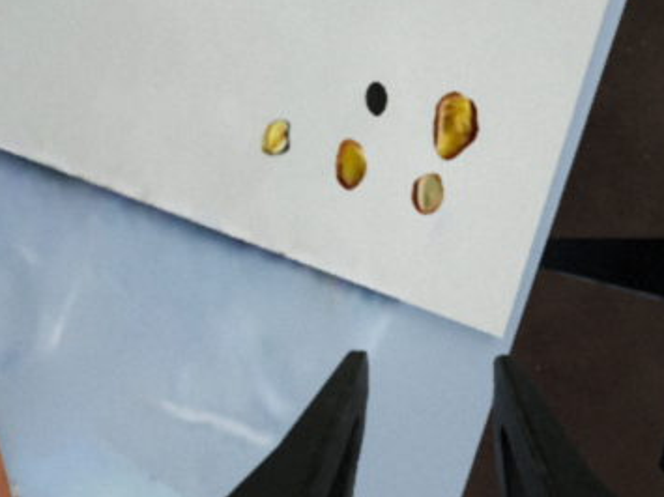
How far off is the spot at pixel (249, 40) from the fallen leaf @ (427, 191) (cm)? No need to be exact. Answer: 13 centimeters
Please compute the straight-line distance between the spot at pixel (326, 28) and the spot at pixel (548, 159). [cm] No need to be exact. Answer: 14 centimeters
Where along the depth axis is the spot at pixel (249, 40), counting from the camera (cm)? No need to be exact. Answer: 20 centimeters
Distance from camera: which is greater, the spot at pixel (548, 159) or the spot at pixel (326, 28)? Answer: The spot at pixel (326, 28)
